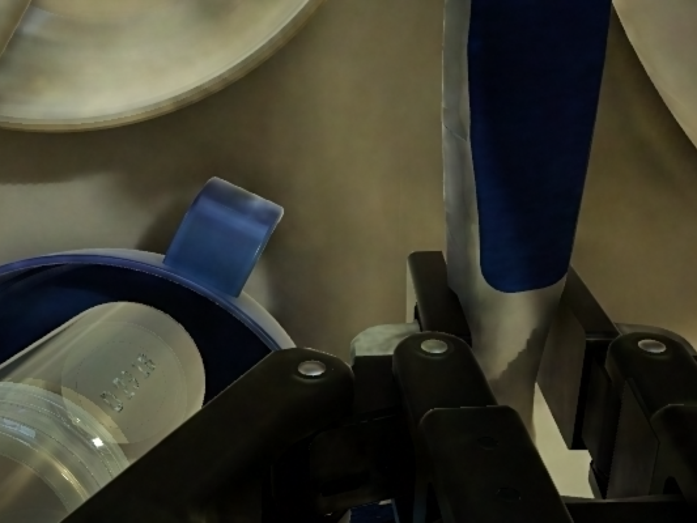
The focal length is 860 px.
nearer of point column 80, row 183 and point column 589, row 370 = point column 589, row 370
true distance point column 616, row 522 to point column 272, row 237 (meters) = 0.143
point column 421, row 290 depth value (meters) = 0.150
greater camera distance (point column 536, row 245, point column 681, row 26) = point column 681, row 26
